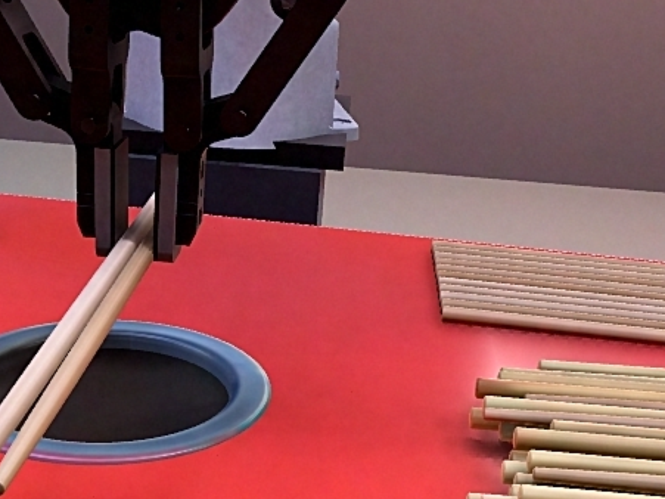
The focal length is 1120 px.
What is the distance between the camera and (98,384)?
431 millimetres

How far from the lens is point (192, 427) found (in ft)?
1.322

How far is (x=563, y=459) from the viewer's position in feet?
1.142

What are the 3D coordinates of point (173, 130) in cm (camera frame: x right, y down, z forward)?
(-5.0, -3.7, 35.6)

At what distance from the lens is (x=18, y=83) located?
35.3 cm

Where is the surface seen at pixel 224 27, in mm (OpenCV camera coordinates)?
(-72, -147, 756)

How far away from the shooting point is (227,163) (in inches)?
30.57

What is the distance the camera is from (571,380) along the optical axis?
407 millimetres

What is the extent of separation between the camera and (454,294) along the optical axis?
0.525m

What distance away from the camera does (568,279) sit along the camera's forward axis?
55.9cm

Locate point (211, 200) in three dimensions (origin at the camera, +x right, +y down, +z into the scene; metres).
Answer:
(-0.084, -0.034, 0.779)

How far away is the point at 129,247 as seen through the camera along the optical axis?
364 mm
